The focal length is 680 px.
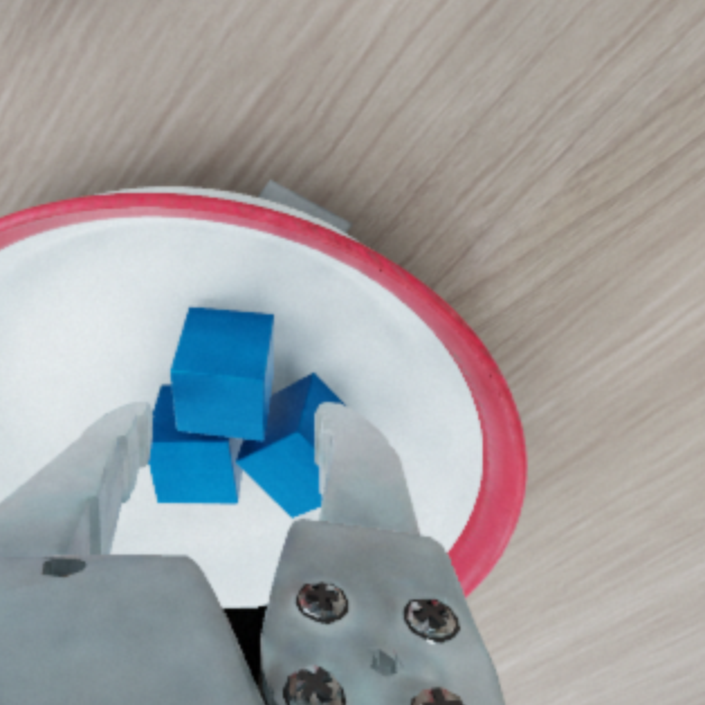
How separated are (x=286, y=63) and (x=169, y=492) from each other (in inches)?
4.14

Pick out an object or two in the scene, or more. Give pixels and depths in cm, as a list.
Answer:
- blue block [214,346]: 15.0 cm

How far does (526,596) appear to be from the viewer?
245 millimetres

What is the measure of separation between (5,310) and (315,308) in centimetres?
7.2

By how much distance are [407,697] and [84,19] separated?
0.386 feet

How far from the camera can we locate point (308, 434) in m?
0.159

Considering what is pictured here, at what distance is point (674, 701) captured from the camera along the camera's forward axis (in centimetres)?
28.5

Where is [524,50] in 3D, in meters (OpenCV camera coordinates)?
(0.032, -0.058, 0.127)

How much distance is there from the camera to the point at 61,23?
0.115 metres

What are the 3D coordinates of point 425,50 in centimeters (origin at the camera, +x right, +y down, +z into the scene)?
(1.4, -5.9, 12.6)

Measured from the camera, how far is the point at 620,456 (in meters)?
0.204

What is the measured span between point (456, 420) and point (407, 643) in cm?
8.9

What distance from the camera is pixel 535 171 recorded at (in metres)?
0.145

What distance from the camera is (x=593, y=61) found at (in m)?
0.130

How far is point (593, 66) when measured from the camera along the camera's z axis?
0.429 ft
